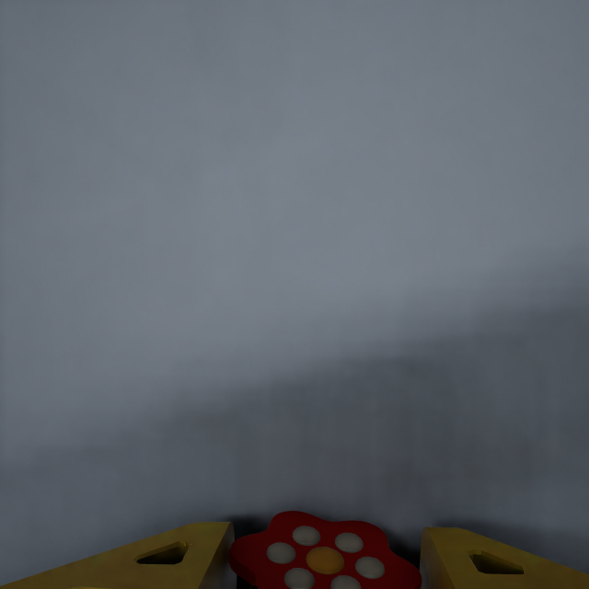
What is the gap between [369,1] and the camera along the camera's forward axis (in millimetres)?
88

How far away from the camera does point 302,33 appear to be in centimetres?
8.9

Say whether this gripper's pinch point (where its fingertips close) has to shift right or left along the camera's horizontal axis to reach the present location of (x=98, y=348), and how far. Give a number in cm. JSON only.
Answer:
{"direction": "left", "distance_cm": 3.2}

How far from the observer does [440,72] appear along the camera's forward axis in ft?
0.289

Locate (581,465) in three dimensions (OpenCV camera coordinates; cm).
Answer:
(3.9, 2.3, 9.3)

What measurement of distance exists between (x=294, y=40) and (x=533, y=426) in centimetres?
6.0

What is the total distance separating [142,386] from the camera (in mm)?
98

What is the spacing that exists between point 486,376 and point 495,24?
45 mm

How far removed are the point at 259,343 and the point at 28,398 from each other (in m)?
0.035

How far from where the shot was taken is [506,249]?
0.090 meters

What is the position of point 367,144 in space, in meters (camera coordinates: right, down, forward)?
(0.010, -0.020, 0.090)

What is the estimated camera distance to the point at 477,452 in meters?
0.094

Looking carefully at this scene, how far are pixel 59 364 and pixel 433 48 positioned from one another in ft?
0.218

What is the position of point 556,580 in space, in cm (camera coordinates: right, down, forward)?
(2.8, 3.1, 7.5)

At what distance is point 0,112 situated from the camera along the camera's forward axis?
94 mm

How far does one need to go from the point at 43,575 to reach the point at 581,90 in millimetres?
85

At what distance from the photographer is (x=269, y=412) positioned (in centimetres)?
9.7

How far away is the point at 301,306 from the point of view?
94mm

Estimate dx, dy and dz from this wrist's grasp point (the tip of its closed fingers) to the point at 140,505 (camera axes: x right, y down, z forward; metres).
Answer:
(-0.026, -0.005, 0.005)

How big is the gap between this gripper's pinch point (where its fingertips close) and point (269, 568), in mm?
11

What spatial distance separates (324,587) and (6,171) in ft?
0.226
